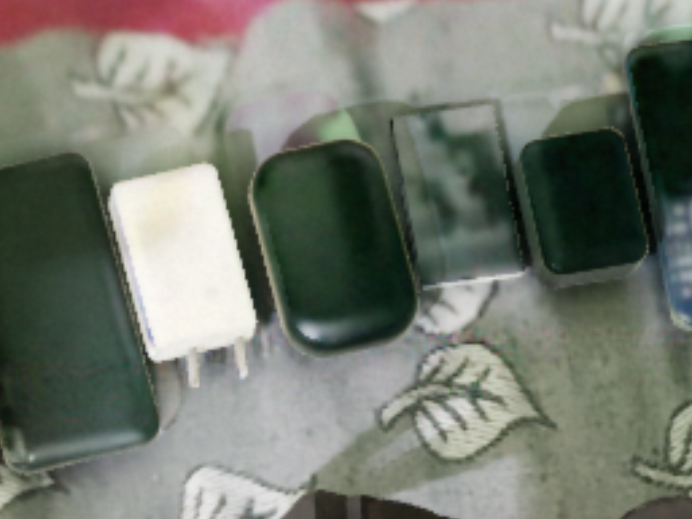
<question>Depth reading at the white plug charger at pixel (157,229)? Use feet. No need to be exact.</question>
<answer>5</answer>
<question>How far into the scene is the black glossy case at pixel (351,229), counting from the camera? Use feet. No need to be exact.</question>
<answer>5</answer>
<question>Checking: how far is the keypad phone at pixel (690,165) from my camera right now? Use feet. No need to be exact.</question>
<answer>6</answer>
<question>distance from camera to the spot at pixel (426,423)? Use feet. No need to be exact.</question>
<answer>6</answer>
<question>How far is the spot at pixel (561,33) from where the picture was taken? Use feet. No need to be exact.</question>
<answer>6</answer>
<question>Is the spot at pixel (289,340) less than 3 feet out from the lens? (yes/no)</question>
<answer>No.</answer>
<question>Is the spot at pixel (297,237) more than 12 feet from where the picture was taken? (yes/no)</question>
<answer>No.</answer>
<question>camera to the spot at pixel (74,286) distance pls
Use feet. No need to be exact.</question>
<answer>5</answer>
